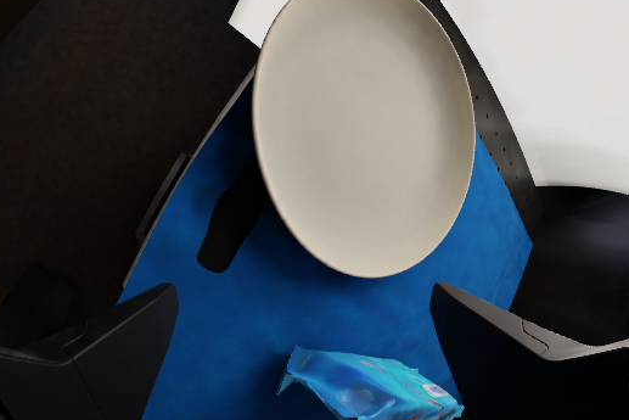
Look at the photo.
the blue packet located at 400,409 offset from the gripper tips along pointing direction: 33 millimeters
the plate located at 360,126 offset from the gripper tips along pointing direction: 131 millimeters
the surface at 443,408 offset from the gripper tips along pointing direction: 57 millimeters
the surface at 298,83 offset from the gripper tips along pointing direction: 109 millimeters
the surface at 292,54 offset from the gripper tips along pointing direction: 107 millimeters
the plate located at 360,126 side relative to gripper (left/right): right
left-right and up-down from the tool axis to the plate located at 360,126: 38 millimeters to the right, 48 millimeters up
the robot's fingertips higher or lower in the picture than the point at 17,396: higher
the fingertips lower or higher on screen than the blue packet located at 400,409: higher
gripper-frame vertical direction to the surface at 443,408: down
